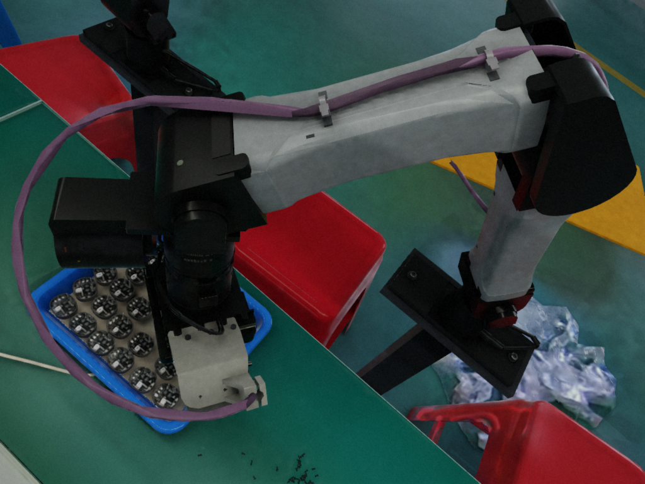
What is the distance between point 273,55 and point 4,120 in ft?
5.032

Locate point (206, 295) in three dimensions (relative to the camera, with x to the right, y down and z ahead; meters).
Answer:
(-0.097, 0.045, 0.383)

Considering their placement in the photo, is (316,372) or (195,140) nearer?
(195,140)

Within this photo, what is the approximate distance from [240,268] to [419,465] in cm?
50.3

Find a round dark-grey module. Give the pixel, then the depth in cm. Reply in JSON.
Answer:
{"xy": [124, 292], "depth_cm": 53.1}

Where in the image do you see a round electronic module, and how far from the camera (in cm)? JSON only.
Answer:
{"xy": [95, 342], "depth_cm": 49.5}

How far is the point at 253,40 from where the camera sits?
2007 millimetres

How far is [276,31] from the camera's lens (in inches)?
82.15

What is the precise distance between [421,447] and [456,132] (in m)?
0.424

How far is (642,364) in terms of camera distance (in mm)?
1691

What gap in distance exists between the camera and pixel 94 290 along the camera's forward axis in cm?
52.3

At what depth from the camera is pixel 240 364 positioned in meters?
0.379

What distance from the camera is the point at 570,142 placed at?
25.7 centimetres

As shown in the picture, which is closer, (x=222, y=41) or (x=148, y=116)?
(x=148, y=116)

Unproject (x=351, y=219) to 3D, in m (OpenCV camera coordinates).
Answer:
(0.064, -0.049, 1.003)

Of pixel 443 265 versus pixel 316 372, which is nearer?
pixel 316 372

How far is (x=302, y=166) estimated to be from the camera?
0.277 m

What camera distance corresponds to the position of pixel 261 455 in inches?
19.63

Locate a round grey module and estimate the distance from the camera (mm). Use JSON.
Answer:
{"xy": [143, 309], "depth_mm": 527}

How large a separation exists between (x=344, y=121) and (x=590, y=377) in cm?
162.7
